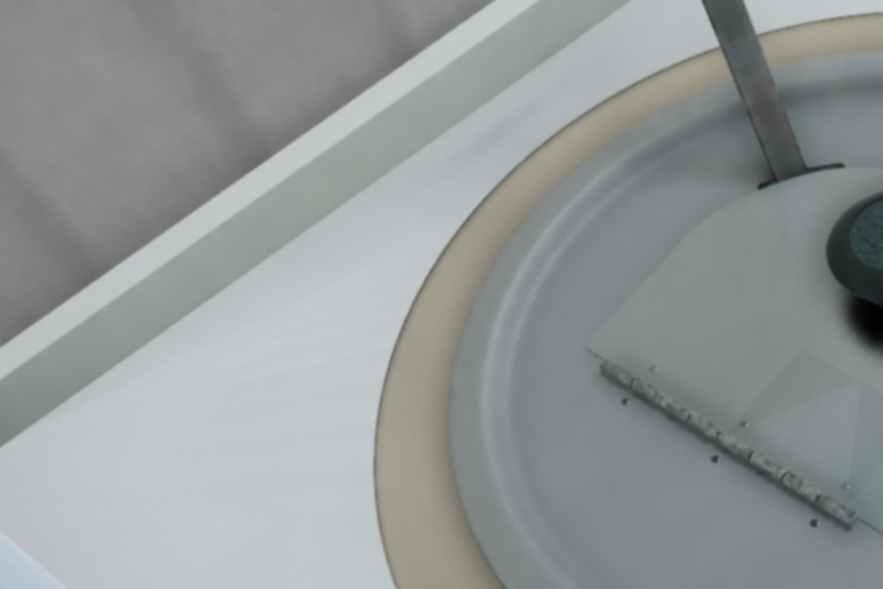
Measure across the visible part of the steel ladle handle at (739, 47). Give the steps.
Physical size ≈ 1.4 cm
Edges: (722, 55), (762, 39)
Size in the image = √((762 - 722)² + (55 - 39)²) = 43 px
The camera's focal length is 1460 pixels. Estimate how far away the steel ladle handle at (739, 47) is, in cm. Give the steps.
Depth = focal length × physical size / size in the image = 1460 × 1.4 / 43 = 47.5 cm
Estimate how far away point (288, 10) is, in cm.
54.6
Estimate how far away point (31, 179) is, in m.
0.535
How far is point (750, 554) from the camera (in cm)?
42.1
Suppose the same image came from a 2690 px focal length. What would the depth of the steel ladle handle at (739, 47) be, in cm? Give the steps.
Depth = focal length × physical size / size in the image = 2690 × 1.4 / 43 = 87.6 cm
